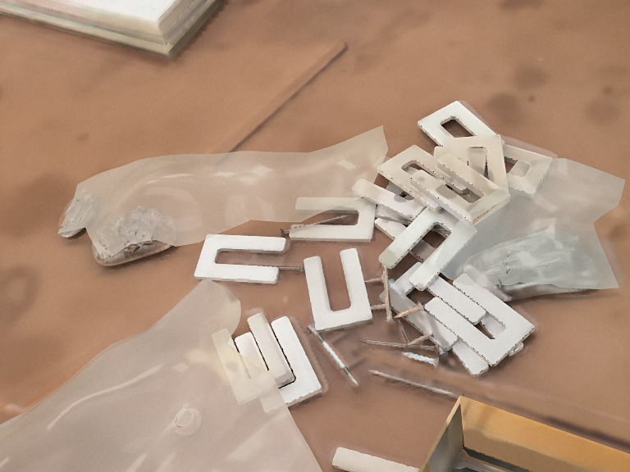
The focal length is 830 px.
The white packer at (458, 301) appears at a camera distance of 17.6 inches.
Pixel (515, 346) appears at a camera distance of 16.8 inches.
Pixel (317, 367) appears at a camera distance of 17.4 inches.
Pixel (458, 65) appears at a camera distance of 22.5 inches.
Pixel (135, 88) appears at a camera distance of 24.1 inches.
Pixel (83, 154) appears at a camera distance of 22.7 inches.
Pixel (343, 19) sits 24.6 inches from the camera.
